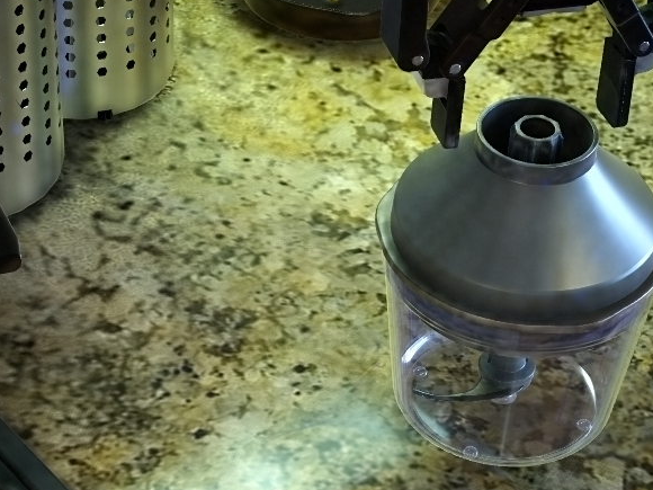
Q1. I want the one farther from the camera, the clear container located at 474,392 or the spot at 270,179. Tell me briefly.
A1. My answer is the spot at 270,179.

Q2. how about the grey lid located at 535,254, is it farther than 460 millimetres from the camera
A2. Yes

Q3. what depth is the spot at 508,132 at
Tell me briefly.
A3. 870 millimetres, roughly.

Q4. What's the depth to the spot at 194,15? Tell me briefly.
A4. It's roughly 1233 millimetres from the lens.

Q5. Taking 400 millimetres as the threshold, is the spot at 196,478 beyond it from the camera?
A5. Yes

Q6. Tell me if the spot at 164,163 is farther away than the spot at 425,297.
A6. Yes

